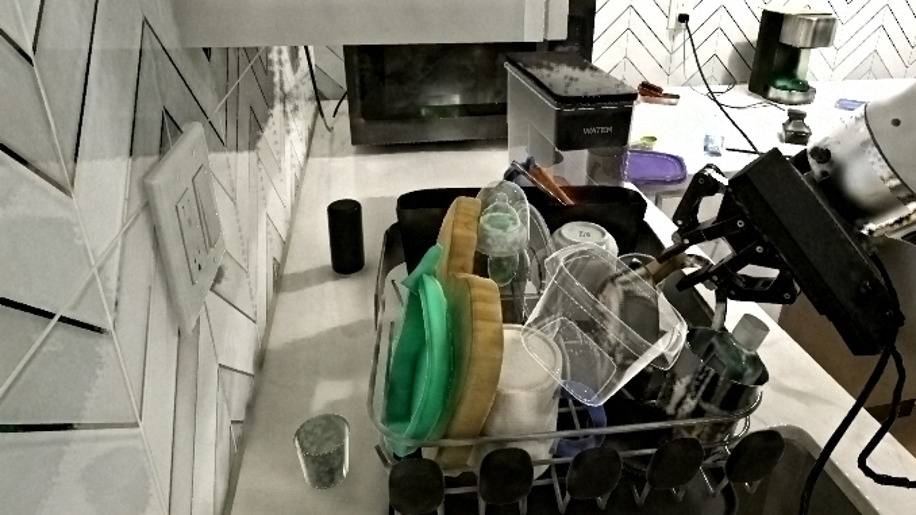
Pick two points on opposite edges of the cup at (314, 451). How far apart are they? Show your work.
Physical size ≈ 4.3 cm
Edges: (297, 451), (348, 451)
Size in the image = 348 − 297 = 51 px
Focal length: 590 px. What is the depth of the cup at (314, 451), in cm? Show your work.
Distance = focal length × physical size ÷ size in the image = 590 × 4.3 ÷ 51 = 49.7 cm
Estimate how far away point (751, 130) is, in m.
1.509
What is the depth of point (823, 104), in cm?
175.4
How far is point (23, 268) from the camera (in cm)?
24.7
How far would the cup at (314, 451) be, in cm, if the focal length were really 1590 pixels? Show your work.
Distance = focal length × physical size ÷ size in the image = 1590 × 4.3 ÷ 51 = 134.1 cm
